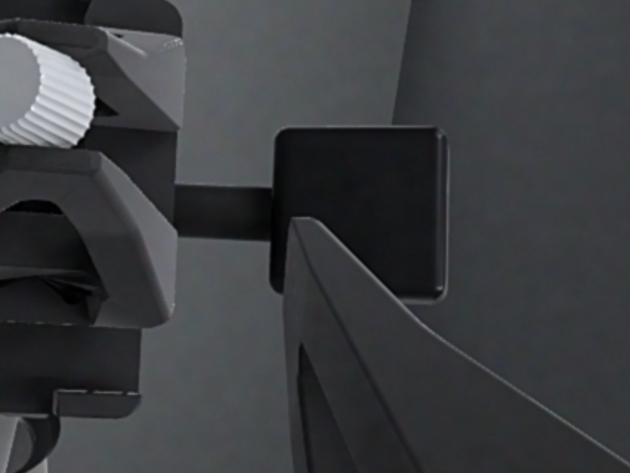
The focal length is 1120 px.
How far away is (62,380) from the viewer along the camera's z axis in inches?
9.79

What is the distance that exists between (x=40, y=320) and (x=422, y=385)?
0.492ft

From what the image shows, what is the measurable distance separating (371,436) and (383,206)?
18.5 cm

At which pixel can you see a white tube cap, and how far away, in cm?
[48,105], 15.2 cm

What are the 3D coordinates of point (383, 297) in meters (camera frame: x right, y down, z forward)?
(0.006, 0.006, 0.104)

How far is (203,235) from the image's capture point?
0.921ft

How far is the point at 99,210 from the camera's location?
0.177m

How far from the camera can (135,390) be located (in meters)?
0.254

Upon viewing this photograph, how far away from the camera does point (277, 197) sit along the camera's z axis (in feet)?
0.901

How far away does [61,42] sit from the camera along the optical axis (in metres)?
0.160

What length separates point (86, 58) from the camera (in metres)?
0.167

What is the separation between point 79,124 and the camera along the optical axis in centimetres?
16.1

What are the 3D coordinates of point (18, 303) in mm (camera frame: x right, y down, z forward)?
(-60, 14, 221)
